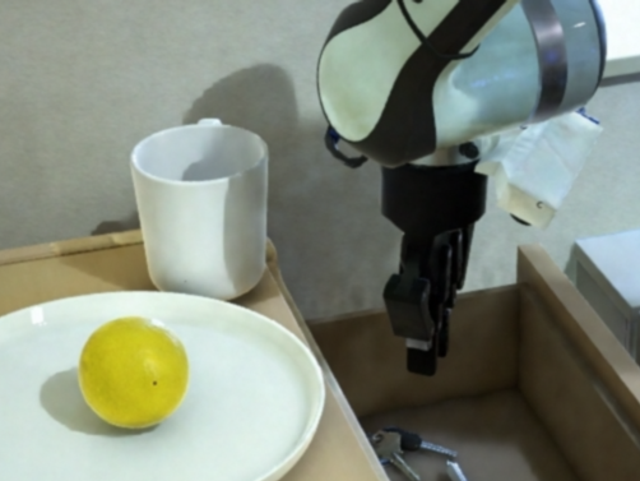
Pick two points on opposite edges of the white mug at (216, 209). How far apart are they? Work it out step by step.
True span: about 8.7 cm
Opposite edges: (137, 209), (266, 209)
Apparent span = 266 - 137 = 129 px
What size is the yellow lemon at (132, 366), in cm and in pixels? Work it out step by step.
True span: about 6.7 cm
Opposite edges: (128, 316), (139, 427)
Apparent span = sqrt((139 - 128)^2 + (427 - 316)^2) = 112 px
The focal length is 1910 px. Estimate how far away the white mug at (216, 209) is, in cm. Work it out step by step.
Depth = focal length * true span / apparent span = 1910 * 8.7 / 129 = 128.8 cm
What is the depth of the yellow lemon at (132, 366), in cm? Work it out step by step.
Depth = focal length * true span / apparent span = 1910 * 6.7 / 112 = 114.3 cm
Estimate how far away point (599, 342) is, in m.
1.361
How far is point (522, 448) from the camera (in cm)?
144.7
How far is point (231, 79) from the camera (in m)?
1.472
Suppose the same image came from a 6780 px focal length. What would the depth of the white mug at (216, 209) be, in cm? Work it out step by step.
Depth = focal length * true span / apparent span = 6780 * 8.7 / 129 = 457.3 cm
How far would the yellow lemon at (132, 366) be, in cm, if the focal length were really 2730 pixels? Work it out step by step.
Depth = focal length * true span / apparent span = 2730 * 6.7 / 112 = 163.3 cm
